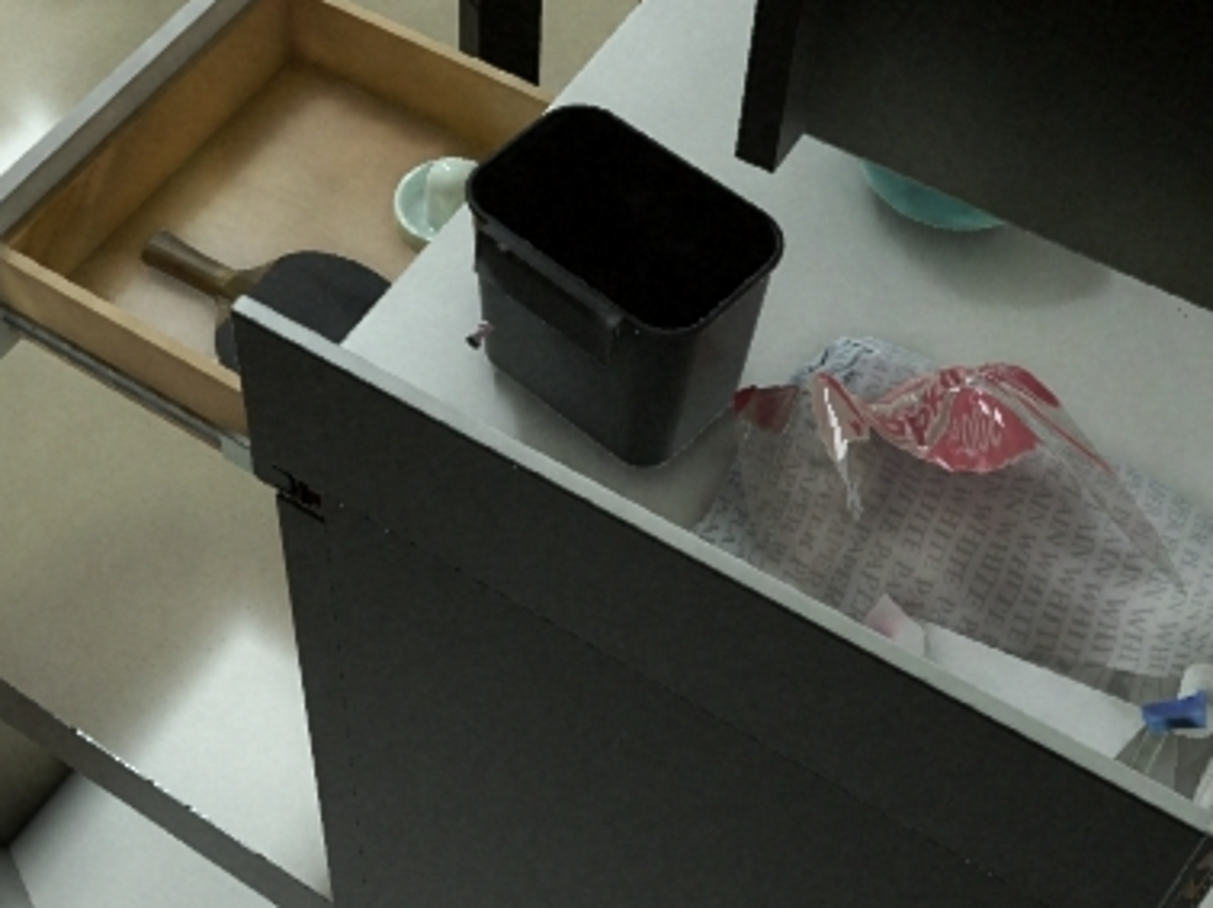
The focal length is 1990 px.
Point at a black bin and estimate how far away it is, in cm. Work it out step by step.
Position in the image: (672, 290)
Edges: (465, 184), (743, 370)
Size in pixels = sqrt((743 - 465)^2 + (370 - 184)^2) = 334 px
True size ≈ 22.1 cm
Depth = focal length * true size / size in pixels = 1990 * 22.1 / 334 = 131.7 cm
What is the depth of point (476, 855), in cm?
159.3
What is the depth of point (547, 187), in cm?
135.4
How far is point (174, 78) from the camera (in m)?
1.69
